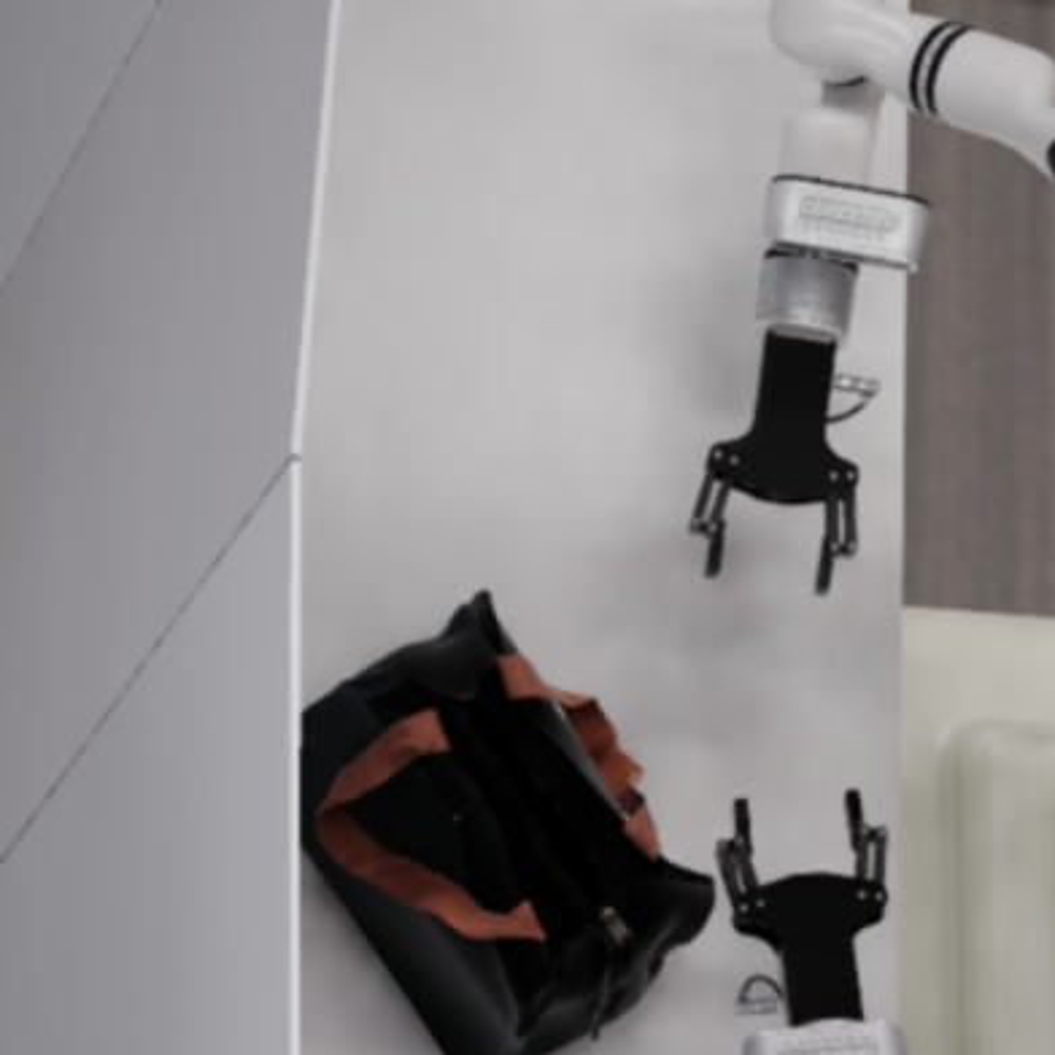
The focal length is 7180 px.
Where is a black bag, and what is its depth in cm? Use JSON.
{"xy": [446, 802], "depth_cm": 413.9}
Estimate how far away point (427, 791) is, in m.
4.14
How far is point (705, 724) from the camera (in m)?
4.38
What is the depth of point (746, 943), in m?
4.36
